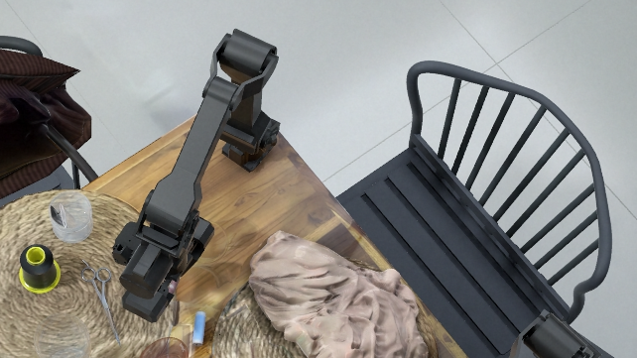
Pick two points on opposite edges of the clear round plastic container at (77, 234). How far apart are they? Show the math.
Real span ≈ 8.6 cm
Opposite edges: (70, 190), (70, 242)
Apparent span = 242 - 190 = 52 px
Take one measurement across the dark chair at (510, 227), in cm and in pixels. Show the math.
Real span ≈ 46.8 cm
Opposite edges: (410, 107), (581, 312)
Apparent span = sqrt((581 - 410)^2 + (312 - 107)^2) = 267 px
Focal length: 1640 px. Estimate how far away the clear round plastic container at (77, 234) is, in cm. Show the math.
Depth = focal length * real span / apparent span = 1640 * 8.6 / 52 = 271.2 cm
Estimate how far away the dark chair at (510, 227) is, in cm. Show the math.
Depth = focal length * real span / apparent span = 1640 * 46.8 / 267 = 287.5 cm
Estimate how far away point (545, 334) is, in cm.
223.4
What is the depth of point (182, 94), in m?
3.618
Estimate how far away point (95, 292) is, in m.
2.625
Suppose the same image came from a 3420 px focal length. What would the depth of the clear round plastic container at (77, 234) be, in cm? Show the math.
Depth = focal length * real span / apparent span = 3420 * 8.6 / 52 = 565.6 cm
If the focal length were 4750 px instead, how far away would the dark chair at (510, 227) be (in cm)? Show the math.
Depth = focal length * real span / apparent span = 4750 * 46.8 / 267 = 832.6 cm
